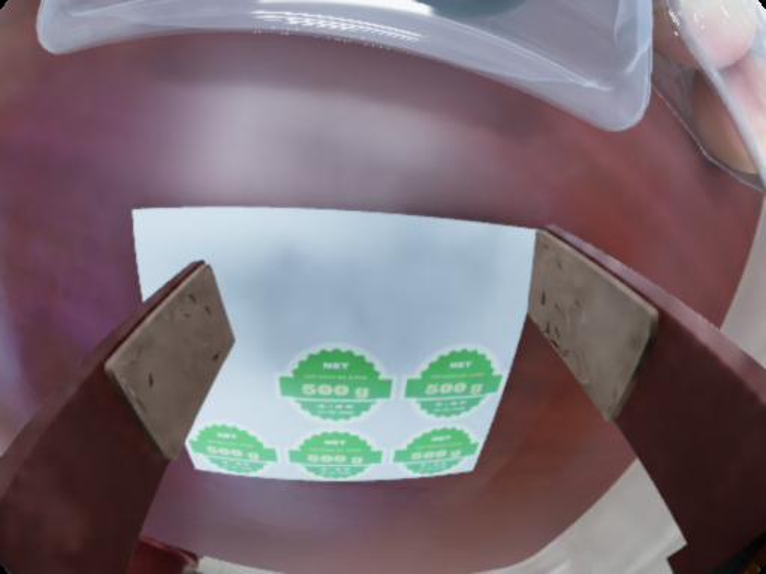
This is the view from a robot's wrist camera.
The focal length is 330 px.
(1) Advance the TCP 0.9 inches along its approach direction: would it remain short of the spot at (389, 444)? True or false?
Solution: true
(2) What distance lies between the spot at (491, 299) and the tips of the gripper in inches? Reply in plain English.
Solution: The separation between the fingertips and the spot at (491, 299) measures 3.4 inches.
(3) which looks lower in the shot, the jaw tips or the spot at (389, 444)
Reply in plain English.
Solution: The spot at (389, 444) is lower in the shot.
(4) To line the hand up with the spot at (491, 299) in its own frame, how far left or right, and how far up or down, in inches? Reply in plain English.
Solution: The sideways and vertical offset from the gripper's axis to the spot at (491, 299) is 2.1 inches right and 1.4 inches down.
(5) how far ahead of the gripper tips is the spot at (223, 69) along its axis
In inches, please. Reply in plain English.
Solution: Along the gripper's pointing direction, the spot at (223, 69) lies ahead of the fingertips by 2.3 inches.
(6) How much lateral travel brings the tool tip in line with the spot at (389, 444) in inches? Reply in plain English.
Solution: For the fingers to line up with the spot at (389, 444), the hand should shift 0.3 inches right.
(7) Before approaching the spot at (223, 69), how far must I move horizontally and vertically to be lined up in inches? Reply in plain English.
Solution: Before approaching the spot at (223, 69), the arm must first move 2.2 inches left and 2.6 inches up.
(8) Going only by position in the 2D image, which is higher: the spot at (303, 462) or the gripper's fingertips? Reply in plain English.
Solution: The gripper's fingertips are higher in the 2D image.
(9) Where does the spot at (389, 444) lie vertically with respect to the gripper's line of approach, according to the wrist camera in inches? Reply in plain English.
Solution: Relative to where the jaws point in the wrist view, the spot at (389, 444) is 4.7 inches down.
